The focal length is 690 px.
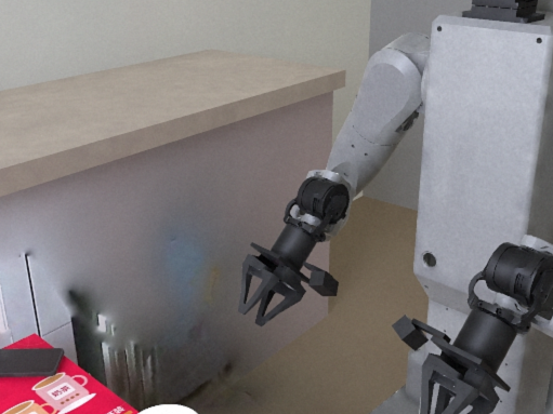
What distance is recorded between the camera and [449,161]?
3.408 ft

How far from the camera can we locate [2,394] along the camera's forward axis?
3.706ft

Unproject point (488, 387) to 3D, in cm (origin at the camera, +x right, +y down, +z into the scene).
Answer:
(23.8, 20.3, 76.8)

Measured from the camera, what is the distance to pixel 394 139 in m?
1.281

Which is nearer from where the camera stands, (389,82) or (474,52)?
(474,52)

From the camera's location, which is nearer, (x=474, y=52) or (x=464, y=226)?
(x=474, y=52)

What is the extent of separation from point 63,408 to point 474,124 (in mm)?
771

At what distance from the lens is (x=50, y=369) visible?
3.871 feet

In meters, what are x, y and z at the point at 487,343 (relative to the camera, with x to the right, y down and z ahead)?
(0.236, 0.152, 0.766)

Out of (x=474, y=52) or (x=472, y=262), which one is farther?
(x=472, y=262)

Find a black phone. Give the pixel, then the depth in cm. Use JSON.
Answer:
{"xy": [52, 360], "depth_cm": 120.3}

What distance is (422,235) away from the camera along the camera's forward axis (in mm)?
1115

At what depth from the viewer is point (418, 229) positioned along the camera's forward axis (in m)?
1.118

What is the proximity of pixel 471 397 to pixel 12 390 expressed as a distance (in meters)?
0.762

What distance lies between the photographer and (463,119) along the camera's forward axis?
1.001m

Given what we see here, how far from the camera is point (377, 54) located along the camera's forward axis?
117.7 cm

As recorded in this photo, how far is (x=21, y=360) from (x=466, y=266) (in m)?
0.769

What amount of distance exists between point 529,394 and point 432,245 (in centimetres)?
34.0
